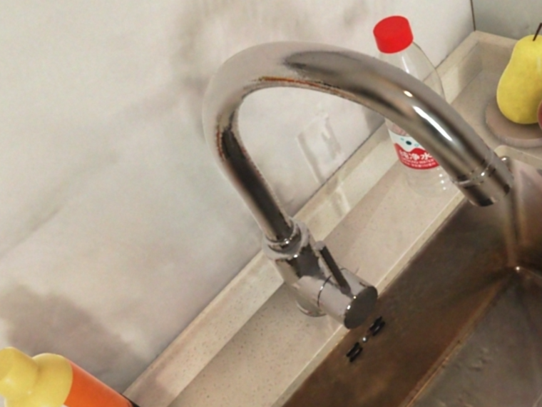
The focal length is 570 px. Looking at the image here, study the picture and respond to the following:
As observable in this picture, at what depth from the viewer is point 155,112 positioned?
1.427 ft

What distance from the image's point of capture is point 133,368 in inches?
21.23

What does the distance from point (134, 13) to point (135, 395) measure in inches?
13.52

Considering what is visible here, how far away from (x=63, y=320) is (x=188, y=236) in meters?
0.127

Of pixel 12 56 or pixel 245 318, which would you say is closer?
pixel 12 56

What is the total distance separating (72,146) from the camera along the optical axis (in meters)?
0.401

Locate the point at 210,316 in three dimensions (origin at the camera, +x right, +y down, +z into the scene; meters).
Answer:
(-0.059, 0.110, 0.555)

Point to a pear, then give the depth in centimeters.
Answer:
[530,77], 57.0 centimeters

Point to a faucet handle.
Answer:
(353, 294)

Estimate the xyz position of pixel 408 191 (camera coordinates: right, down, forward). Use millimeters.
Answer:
(149, -14, 618)

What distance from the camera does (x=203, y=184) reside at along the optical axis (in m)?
0.499

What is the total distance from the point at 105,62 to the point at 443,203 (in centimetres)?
36.9

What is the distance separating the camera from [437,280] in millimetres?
632

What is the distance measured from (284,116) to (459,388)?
0.399m

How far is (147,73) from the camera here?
0.416 m

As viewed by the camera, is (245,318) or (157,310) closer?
(157,310)

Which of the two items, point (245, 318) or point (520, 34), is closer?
point (245, 318)

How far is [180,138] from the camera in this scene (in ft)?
1.513

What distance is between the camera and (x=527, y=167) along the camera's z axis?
0.610 metres
